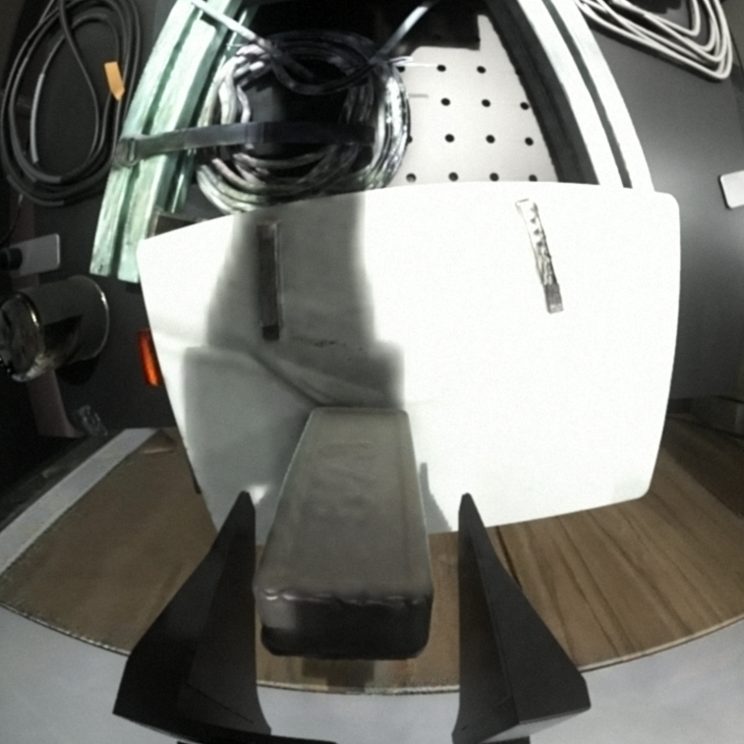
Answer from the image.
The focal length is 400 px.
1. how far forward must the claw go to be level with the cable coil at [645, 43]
~201 millimeters.
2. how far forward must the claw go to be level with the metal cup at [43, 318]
~85 millimeters.
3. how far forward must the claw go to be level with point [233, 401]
~79 millimeters.
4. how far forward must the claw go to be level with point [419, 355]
~86 millimeters.
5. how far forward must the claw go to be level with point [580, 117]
~129 millimeters.
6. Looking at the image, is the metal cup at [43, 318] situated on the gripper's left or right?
Left.
